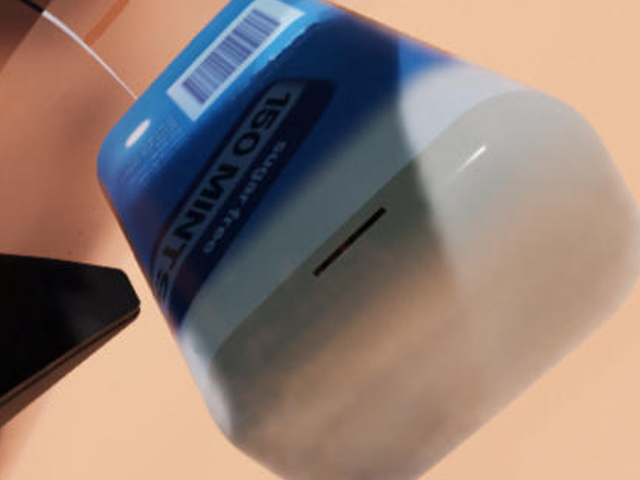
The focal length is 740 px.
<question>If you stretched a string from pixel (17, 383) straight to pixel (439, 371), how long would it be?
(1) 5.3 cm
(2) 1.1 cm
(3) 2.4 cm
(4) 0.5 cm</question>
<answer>(1) 5.3 cm</answer>
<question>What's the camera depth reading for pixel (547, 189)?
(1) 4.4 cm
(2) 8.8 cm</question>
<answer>(2) 8.8 cm</answer>
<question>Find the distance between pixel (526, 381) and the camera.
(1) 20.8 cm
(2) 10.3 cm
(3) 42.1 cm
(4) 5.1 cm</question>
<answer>(2) 10.3 cm</answer>
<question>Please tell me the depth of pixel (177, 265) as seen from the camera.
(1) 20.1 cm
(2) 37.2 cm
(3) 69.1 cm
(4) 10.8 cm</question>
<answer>(4) 10.8 cm</answer>
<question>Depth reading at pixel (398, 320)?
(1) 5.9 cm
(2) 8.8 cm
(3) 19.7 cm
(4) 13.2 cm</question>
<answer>(2) 8.8 cm</answer>
